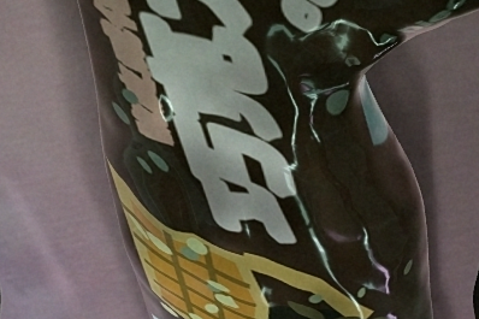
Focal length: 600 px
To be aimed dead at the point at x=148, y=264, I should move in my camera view down.
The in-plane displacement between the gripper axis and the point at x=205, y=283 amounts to 0.8 cm to the left and 4.0 cm down.
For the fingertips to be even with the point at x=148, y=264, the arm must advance 3.6 cm.
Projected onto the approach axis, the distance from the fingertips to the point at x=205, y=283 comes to 2.7 cm.
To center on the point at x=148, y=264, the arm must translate left.
